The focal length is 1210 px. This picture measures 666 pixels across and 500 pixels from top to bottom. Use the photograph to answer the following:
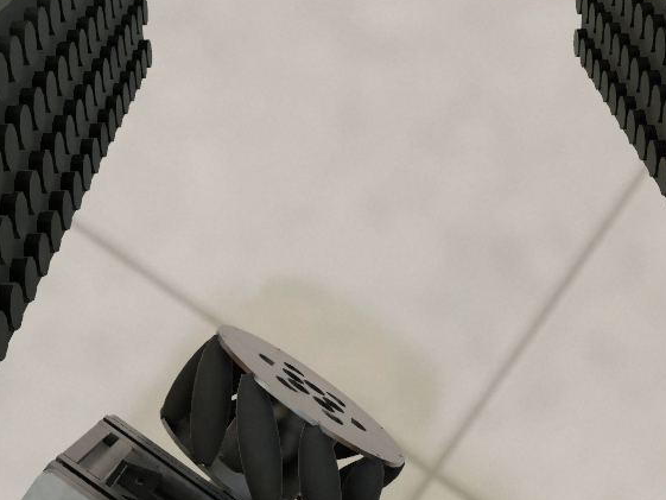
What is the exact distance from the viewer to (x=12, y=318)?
0.256 ft

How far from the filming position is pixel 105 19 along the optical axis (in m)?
0.109

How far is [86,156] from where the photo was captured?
100 mm

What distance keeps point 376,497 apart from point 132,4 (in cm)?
77.9

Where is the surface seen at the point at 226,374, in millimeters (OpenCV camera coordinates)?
(-77, 89, 871)

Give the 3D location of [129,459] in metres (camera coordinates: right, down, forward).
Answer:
(-0.137, 0.141, 0.824)

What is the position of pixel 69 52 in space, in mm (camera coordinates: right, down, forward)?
(-21, -16, 95)

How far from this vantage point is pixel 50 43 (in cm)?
9.3

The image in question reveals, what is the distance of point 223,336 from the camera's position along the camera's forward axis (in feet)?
2.925

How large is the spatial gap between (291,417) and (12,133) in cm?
81.5

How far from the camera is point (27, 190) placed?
0.083m

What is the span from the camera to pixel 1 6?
0.267ft

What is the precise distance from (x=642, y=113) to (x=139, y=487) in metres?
0.771

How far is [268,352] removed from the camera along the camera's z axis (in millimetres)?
952

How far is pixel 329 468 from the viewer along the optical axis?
33.02 inches
